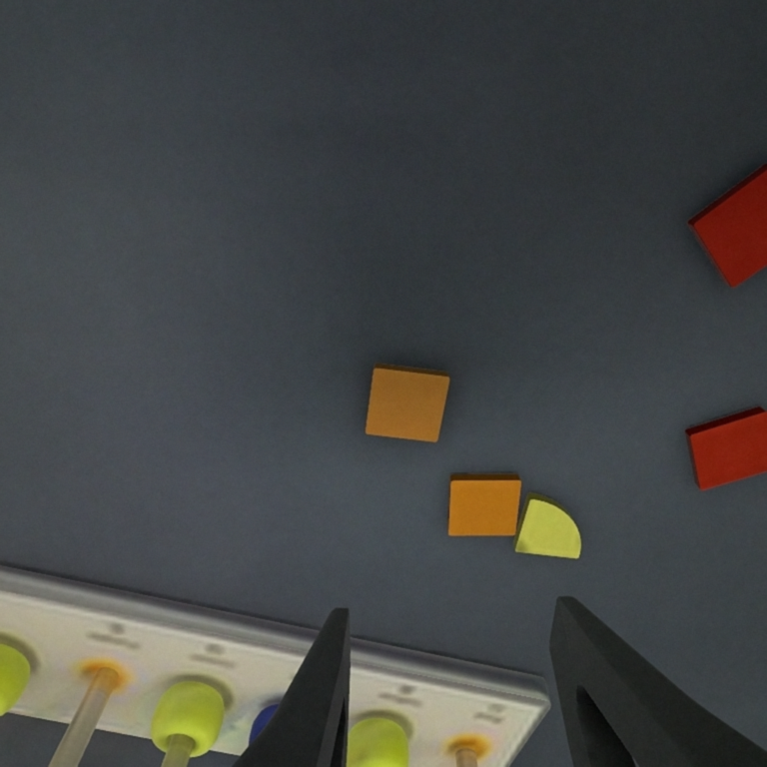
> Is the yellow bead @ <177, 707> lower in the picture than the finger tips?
Yes.
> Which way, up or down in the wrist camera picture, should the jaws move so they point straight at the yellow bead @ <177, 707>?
Down.
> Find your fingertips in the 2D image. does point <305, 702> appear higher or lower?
Lower.
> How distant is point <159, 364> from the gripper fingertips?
12.5 cm.
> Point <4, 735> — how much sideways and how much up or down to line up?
Left 19.6 cm, then down 17.6 cm.
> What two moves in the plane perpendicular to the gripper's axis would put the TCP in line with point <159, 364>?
Left 8.7 cm, then up 2.0 cm.
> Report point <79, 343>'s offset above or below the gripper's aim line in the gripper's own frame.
Up 2.7 cm.
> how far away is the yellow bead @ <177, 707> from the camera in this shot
21.5 cm.
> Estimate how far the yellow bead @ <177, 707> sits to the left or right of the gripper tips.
Left 9.3 cm.
